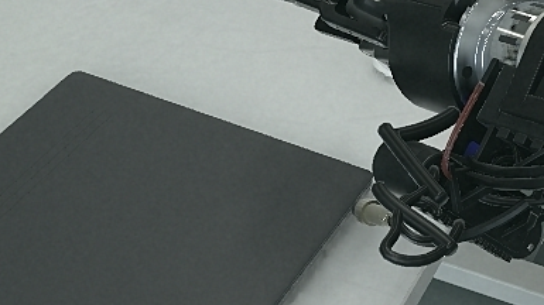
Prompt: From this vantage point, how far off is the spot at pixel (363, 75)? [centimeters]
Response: 95.8 centimetres.

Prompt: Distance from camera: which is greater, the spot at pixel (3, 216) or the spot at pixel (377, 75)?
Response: The spot at pixel (377, 75).

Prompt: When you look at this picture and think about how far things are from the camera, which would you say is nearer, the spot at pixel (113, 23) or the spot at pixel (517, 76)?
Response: The spot at pixel (517, 76).

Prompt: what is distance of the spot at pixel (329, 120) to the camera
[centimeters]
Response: 91.6 centimetres.

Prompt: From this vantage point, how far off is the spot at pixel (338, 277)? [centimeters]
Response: 80.1 centimetres.

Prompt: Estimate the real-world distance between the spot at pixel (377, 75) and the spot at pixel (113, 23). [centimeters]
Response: 18.5 centimetres.

